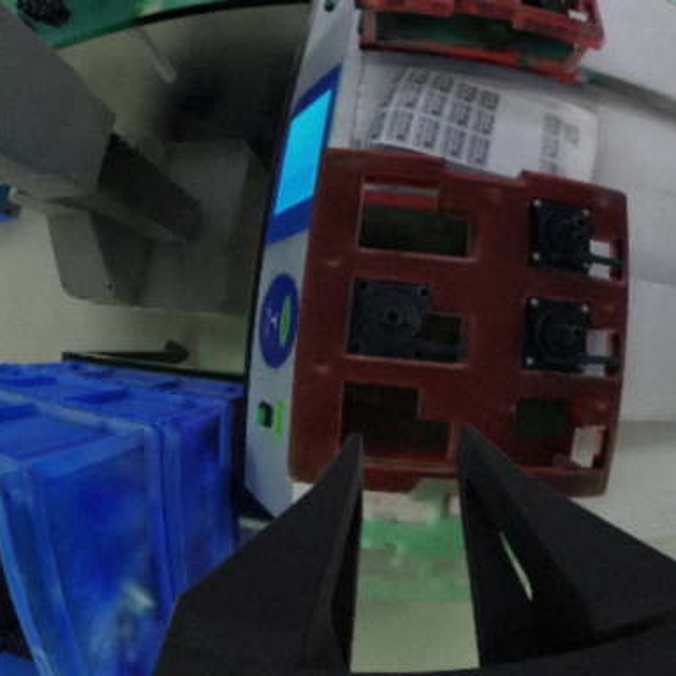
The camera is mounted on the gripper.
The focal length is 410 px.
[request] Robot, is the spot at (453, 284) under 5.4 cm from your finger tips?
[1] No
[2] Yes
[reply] [1] No
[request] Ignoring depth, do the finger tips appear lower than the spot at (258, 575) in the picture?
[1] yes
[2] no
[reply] [2] no
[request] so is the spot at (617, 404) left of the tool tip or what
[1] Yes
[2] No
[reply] [2] No
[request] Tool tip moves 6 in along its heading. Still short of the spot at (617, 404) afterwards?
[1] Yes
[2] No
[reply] [2] No
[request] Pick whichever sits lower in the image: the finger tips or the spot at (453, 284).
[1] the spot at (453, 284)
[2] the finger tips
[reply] [2] the finger tips
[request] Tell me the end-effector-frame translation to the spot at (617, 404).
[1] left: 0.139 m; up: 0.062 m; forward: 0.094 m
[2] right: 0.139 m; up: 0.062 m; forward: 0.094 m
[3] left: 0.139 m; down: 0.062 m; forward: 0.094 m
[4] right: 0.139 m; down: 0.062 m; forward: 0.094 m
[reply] [4] right: 0.139 m; down: 0.062 m; forward: 0.094 m
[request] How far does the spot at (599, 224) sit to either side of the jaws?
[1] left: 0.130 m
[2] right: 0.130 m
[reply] [2] right: 0.130 m
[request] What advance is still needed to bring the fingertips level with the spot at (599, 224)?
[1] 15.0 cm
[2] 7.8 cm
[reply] [1] 15.0 cm
